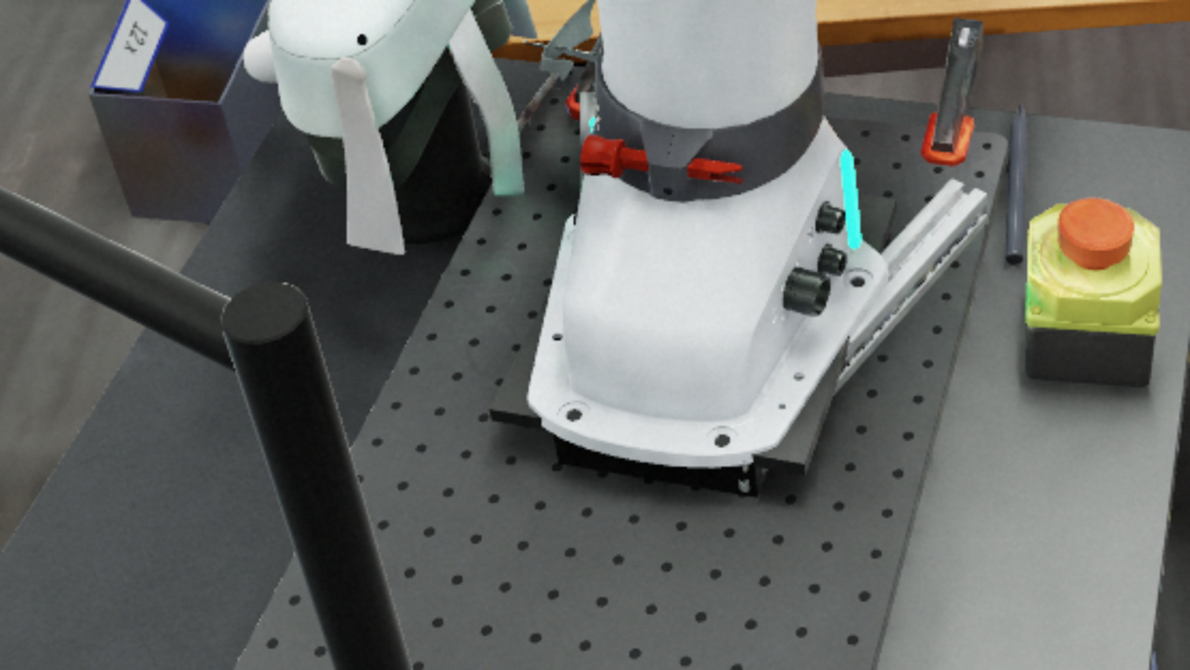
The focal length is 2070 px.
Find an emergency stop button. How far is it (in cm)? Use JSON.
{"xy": [1111, 260], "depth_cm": 108.7}
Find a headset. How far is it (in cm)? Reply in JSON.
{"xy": [375, 73], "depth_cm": 108.0}
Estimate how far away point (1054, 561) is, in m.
1.05
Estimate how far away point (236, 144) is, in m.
2.52
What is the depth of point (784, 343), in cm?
108.8
